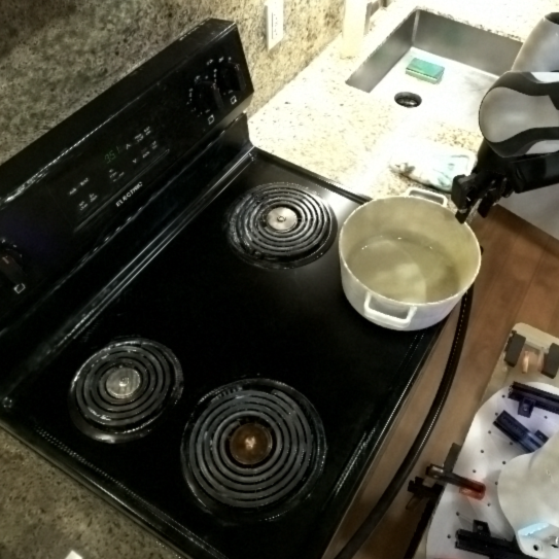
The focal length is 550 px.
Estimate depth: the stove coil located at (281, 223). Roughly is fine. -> about 112 cm
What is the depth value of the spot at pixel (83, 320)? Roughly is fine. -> about 99 cm
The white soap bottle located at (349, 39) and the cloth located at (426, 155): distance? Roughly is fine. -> about 48 cm
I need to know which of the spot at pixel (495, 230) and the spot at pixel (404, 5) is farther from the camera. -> the spot at pixel (495, 230)
